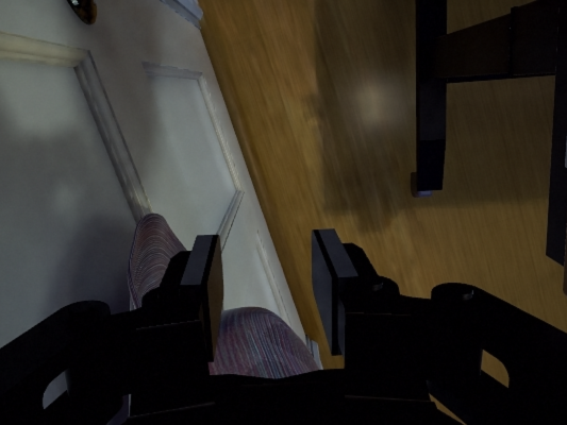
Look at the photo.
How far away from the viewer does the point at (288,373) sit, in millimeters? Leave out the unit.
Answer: 368
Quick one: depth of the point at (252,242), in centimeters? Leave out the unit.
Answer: 106.6
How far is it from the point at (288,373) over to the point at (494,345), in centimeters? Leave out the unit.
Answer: 28.6
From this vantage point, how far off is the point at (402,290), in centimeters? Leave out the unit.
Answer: 150.2
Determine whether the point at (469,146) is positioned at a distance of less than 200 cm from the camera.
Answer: yes
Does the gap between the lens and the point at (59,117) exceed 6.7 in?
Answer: yes
